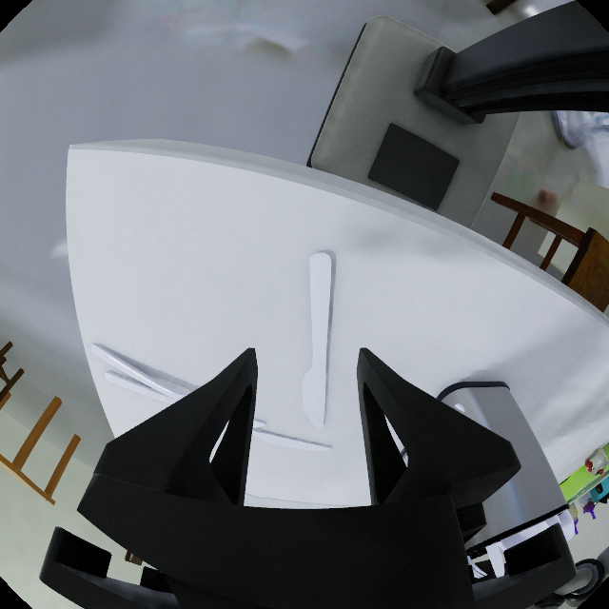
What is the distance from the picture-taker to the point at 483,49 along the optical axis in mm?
253

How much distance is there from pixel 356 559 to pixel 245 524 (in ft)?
0.06

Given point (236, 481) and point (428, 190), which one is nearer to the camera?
point (236, 481)

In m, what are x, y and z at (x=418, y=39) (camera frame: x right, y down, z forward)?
(0.265, -0.617, 0.408)

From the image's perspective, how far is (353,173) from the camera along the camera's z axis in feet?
1.97

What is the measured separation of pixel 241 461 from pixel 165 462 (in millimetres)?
53

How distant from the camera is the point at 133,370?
0.20 metres

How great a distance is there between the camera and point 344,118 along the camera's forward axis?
0.53 meters

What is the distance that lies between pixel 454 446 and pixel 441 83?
65.1 centimetres

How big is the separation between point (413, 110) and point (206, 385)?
0.70 meters

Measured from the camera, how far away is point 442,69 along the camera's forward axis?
1.271ft

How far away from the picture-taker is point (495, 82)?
25.0cm

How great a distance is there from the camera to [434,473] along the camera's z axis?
0.148ft

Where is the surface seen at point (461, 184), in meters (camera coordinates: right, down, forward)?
(0.396, -0.304, 0.590)

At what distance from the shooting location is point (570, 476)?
43.8 cm

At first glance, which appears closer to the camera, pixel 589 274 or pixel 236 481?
pixel 236 481

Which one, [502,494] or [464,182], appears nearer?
[502,494]
